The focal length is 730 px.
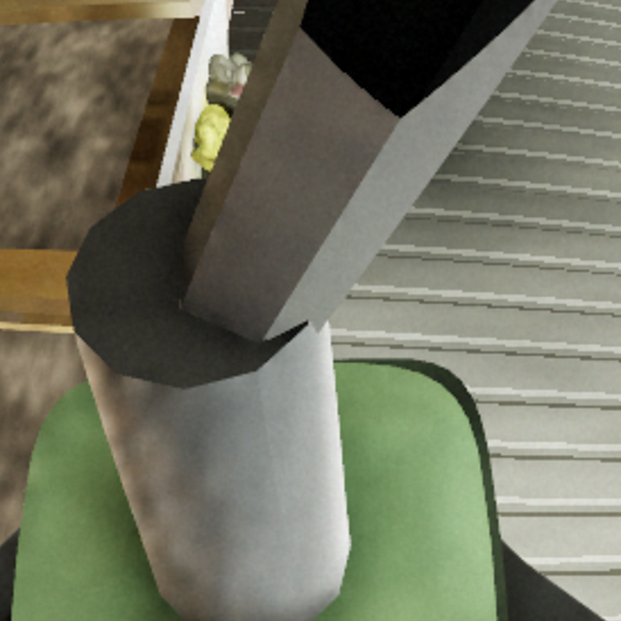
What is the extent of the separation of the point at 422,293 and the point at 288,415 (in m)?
1.685

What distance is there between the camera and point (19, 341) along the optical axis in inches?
53.21

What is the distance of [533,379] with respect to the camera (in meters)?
1.575

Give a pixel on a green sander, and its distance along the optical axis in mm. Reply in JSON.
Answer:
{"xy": [268, 608], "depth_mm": 49}

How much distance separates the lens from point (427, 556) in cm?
6.1

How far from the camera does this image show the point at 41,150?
5.377 ft

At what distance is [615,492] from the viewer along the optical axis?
56.47 inches

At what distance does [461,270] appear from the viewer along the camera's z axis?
1728 millimetres

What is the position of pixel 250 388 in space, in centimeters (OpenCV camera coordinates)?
(-0.2, 0.3, 2.6)

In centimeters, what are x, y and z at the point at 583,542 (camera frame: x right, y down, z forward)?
(56.5, 46.5, 137.3)

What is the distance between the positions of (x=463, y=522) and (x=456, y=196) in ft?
6.106

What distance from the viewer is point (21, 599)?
0.059 m

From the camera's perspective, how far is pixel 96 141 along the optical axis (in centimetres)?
165.8
